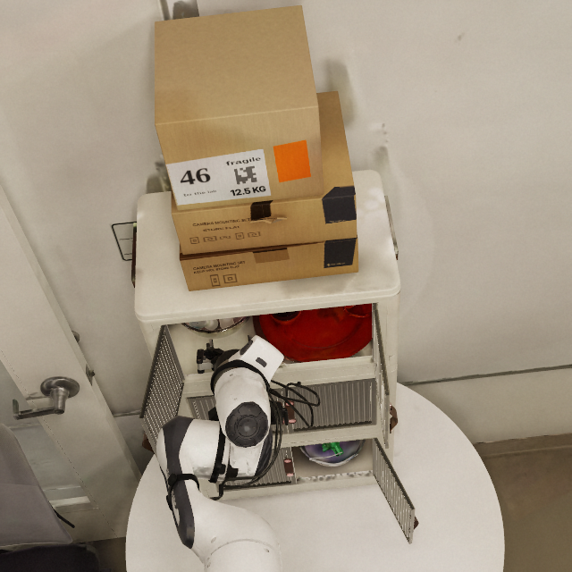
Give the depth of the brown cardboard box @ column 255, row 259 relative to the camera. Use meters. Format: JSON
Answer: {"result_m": 1.53}
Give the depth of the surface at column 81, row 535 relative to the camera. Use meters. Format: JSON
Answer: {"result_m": 2.88}
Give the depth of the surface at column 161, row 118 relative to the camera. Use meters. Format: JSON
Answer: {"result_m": 1.28}
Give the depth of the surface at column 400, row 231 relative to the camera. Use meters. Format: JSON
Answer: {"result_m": 2.01}
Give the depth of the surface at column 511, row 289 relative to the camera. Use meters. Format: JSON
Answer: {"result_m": 2.22}
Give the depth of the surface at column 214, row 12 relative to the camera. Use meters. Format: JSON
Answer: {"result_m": 1.50}
